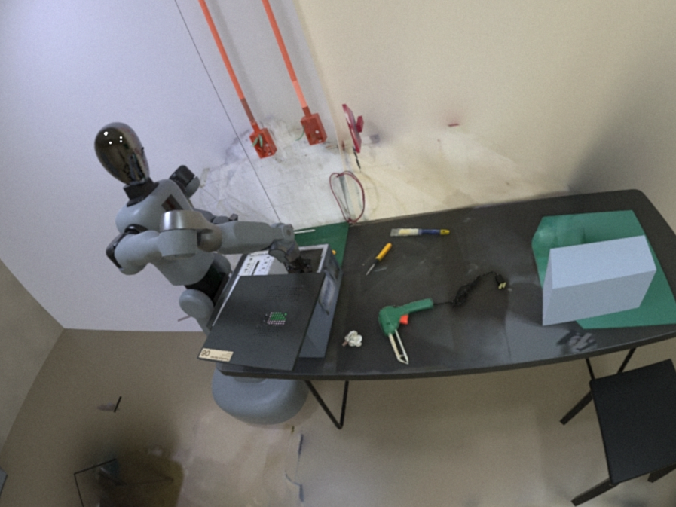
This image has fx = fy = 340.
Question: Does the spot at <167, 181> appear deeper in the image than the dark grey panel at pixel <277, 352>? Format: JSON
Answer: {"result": true}

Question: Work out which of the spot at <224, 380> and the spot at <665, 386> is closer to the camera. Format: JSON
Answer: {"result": "spot at <665, 386>"}

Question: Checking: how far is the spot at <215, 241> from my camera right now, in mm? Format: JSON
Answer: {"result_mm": 808}

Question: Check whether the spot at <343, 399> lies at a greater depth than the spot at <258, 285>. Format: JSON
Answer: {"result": true}

